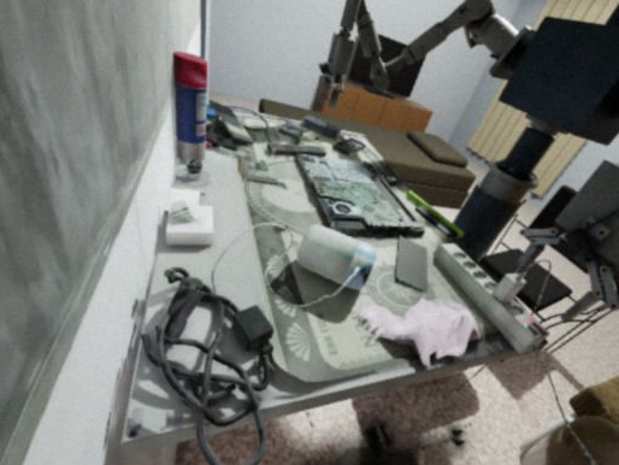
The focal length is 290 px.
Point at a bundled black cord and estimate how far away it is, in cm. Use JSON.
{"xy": [253, 319], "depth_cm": 36.2}
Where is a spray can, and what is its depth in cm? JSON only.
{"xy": [193, 84], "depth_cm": 55.8}
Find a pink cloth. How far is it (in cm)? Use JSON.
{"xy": [425, 324], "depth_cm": 43.4}
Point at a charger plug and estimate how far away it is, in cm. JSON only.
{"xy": [512, 286], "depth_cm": 50.4}
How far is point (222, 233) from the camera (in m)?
0.502
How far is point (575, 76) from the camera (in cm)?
71.0
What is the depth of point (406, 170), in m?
2.417
